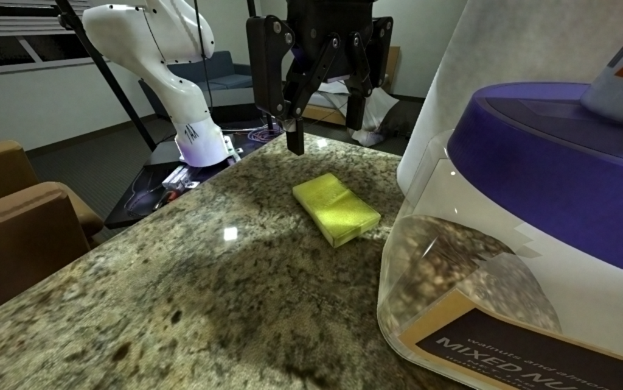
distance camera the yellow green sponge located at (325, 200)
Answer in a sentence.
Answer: That's 0.259 m.
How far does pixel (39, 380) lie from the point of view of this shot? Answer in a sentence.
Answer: That's 0.145 m.
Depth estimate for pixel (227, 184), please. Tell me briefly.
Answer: 0.321 m, roughly.
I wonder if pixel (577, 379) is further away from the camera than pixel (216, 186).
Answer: no
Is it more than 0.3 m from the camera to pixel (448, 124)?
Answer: no
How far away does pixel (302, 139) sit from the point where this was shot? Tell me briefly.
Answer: About 0.183 m from the camera.
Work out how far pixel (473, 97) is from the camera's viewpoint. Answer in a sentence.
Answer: Pixel (473, 97) sits about 0.086 m away.
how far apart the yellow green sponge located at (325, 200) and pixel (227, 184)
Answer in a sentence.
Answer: That's roughly 0.177 m.
